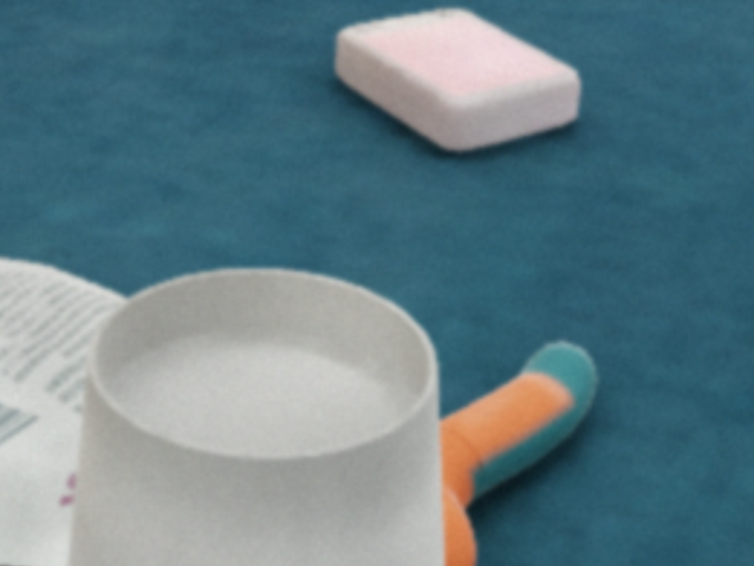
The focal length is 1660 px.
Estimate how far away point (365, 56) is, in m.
0.581
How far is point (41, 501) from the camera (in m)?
0.357
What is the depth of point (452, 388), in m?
0.423
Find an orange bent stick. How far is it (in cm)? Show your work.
Position in the image: (553, 394)
Edges: (505, 384), (551, 447)
Span in pixels = √((551 - 505)² + (447 - 384)²) = 78 px
True span ≈ 1.8 cm
Depth = focal length · true span / span in pixels = 1660 · 1.8 / 78 = 38.3 cm
